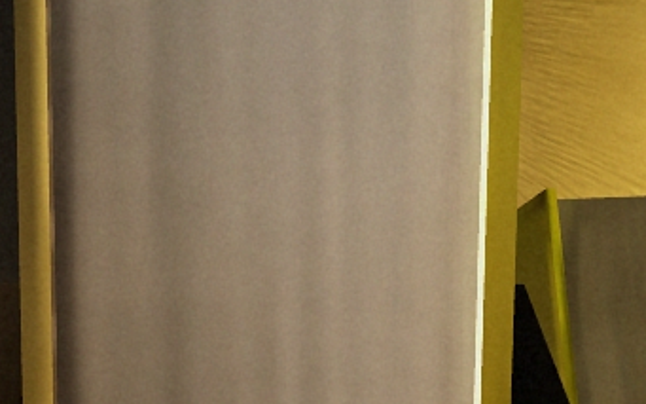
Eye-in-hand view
What's the camera depth reading for the spot at (434, 14)?
Answer:
4 in.
Need depth of the spot at (48, 340) from the camera.
Answer:
4 in.
Estimate the distance that separates the spot at (434, 14) and the spot at (150, 110).
Answer:
1 in.
What's the distance to the spot at (76, 169) from the camera position?
Answer:
4 in.
At what distance from the camera does the spot at (421, 188) appear?
Answer:
4 in.
Quick one: depth of the spot at (50, 202)?
Answer:
4 in.
